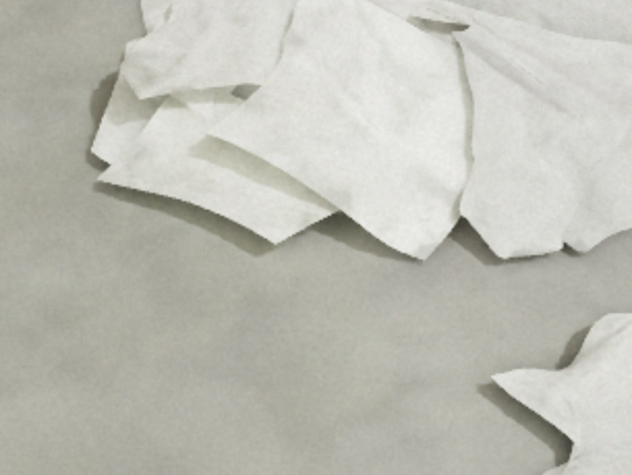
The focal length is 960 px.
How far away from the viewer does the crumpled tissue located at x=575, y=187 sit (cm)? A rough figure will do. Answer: 50
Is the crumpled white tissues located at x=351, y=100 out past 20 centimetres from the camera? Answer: yes
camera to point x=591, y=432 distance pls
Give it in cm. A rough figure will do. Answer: 41
